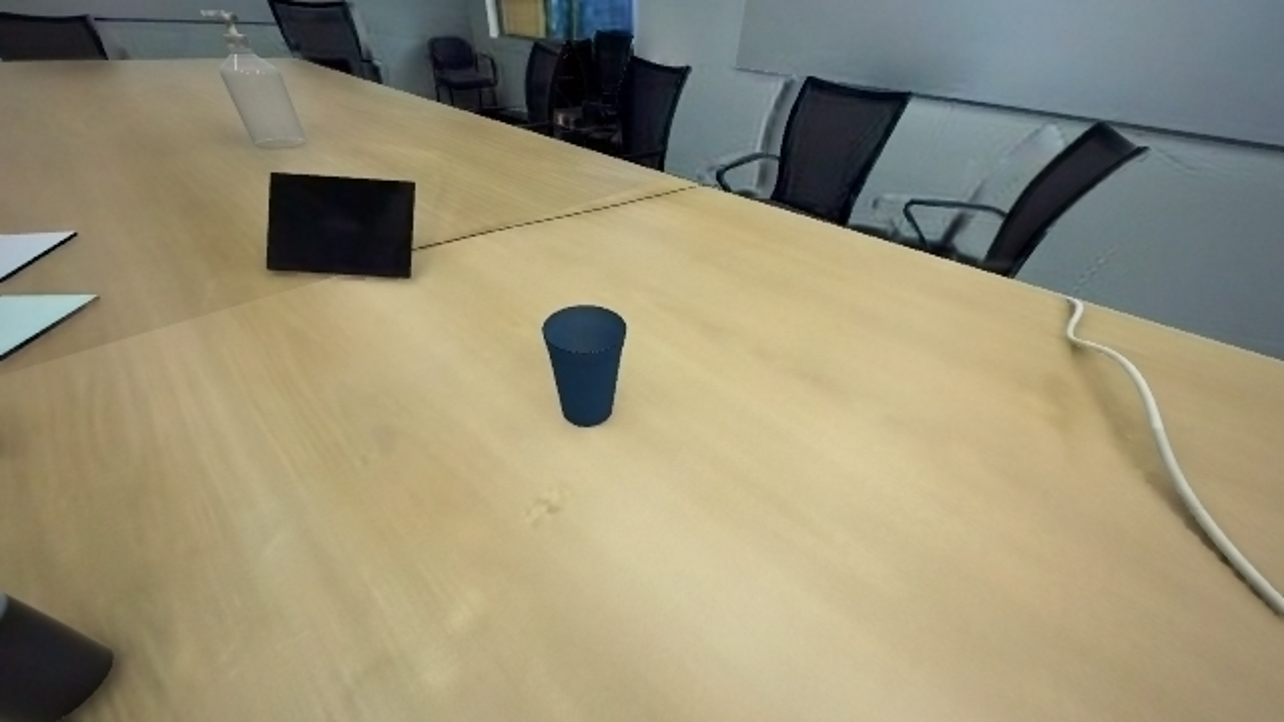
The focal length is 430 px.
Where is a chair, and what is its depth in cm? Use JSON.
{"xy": [1060, 207], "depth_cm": 113.8}
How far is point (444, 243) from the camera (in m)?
0.837
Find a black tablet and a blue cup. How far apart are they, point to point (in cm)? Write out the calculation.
Black tablet: at (370, 229), depth ~ 71.3 cm
Blue cup: at (568, 341), depth ~ 48.7 cm
Gap in the image plane ~ 41.7 cm
Depth gap = 71.3 - 48.7 = 22.6 cm
Straight-line distance = sqrt(gap in the image plane**2 + depth gap**2) = sqrt(41.7**2 + 22.6**2) = 47.4 cm
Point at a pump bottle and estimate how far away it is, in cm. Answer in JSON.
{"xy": [251, 97], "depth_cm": 116.4}
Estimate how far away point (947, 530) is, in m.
0.415
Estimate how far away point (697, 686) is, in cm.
30.7
